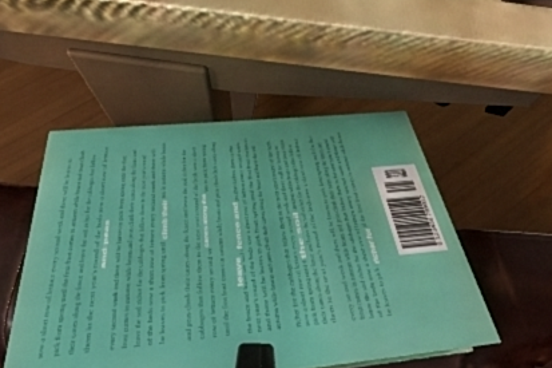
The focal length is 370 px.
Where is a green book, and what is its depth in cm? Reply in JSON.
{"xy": [115, 266], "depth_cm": 19.4}
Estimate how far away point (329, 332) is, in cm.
18.3
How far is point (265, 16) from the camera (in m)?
0.19
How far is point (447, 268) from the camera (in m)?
0.20
